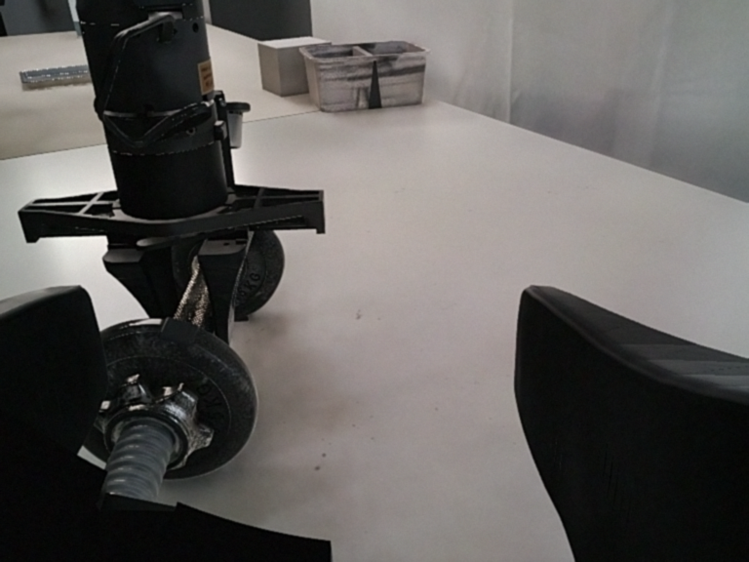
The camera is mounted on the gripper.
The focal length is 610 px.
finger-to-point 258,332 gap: 34.2 centimetres
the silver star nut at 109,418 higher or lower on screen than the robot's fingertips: lower
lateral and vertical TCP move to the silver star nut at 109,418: left 10.9 centimetres; down 10.9 centimetres
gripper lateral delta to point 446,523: right 4.6 centimetres
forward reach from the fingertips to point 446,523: 13.6 centimetres
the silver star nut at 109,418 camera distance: 27.7 centimetres
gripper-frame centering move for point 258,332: left 7.2 centimetres; down 14.3 centimetres
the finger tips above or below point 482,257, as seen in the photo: below
